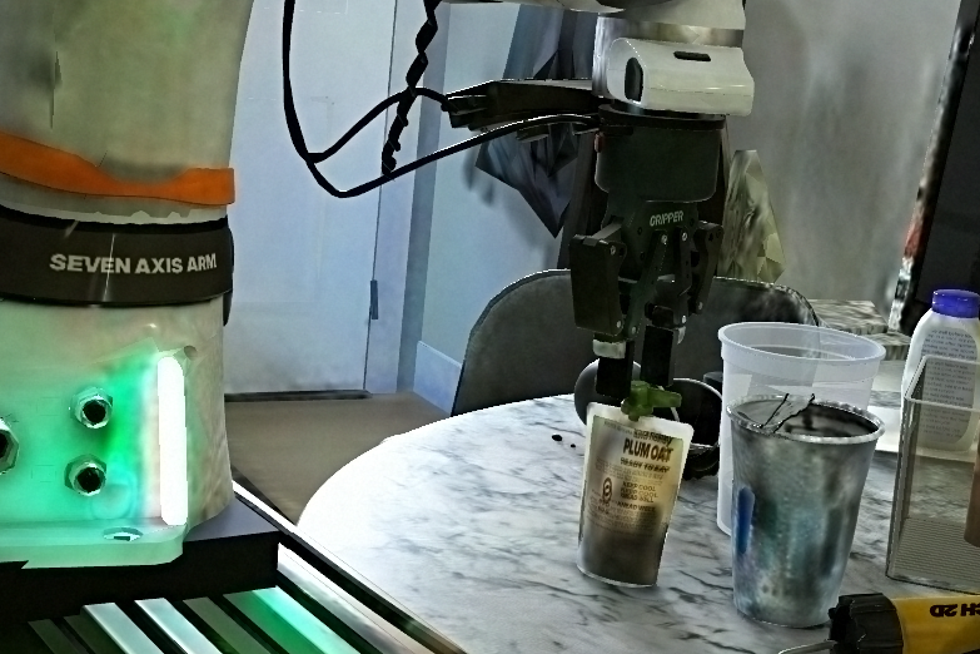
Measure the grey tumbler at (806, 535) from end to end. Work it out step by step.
True span ≈ 14.0 cm
Endpoints: (806, 395), (806, 626)
Span in the image = 626 − 395 = 231 px
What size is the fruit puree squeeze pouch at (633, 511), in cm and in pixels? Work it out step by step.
True span ≈ 13.0 cm
Endpoints: (628, 586), (643, 381)
Span in the image = √((643 − 628)² + (586 − 381)²) = 206 px
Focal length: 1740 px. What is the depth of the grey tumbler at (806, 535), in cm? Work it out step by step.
Depth = focal length × true span ÷ span in the image = 1740 × 14.0 ÷ 231 = 105.5 cm
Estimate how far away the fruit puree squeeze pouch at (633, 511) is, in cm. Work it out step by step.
Depth = focal length × true span ÷ span in the image = 1740 × 13.0 ÷ 206 = 109.8 cm
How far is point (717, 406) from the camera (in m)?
1.361
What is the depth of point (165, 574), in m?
0.753
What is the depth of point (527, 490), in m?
1.270
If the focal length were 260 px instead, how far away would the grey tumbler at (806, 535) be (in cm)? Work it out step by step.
Depth = focal length × true span ÷ span in the image = 260 × 14.0 ÷ 231 = 15.8 cm
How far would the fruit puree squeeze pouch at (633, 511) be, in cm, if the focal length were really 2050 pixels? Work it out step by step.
Depth = focal length × true span ÷ span in the image = 2050 × 13.0 ÷ 206 = 129.4 cm
